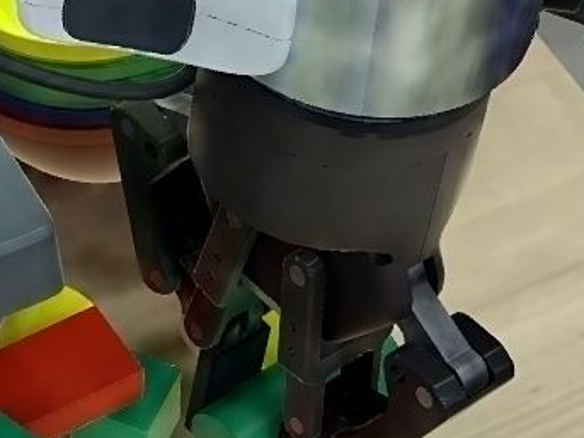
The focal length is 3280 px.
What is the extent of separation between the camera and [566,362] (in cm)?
103.1

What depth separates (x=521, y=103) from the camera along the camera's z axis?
3.609ft

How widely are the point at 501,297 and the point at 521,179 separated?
0.050 metres

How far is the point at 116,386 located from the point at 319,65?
20.8cm

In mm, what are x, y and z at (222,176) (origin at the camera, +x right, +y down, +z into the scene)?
(-18, -11, 838)

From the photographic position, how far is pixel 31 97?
0.965 m

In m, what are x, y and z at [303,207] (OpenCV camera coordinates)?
(0.003, -0.003, 0.828)

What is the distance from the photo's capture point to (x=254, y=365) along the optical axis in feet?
3.115

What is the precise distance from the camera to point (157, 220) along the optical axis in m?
0.919

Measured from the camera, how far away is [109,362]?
38.14 inches

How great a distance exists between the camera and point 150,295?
1.041 meters

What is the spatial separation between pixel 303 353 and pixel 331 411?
2.7cm

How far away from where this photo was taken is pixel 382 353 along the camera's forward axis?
3.120 ft

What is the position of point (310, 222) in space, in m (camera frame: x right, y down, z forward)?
(0.005, 0.001, 0.831)

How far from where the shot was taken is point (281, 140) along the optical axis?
815 mm
